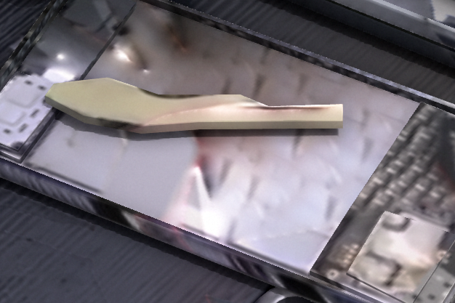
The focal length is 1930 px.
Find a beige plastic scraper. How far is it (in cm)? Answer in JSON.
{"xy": [103, 99], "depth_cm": 53.6}
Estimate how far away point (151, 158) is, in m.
0.530
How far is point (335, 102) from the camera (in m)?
0.540
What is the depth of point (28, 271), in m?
0.513
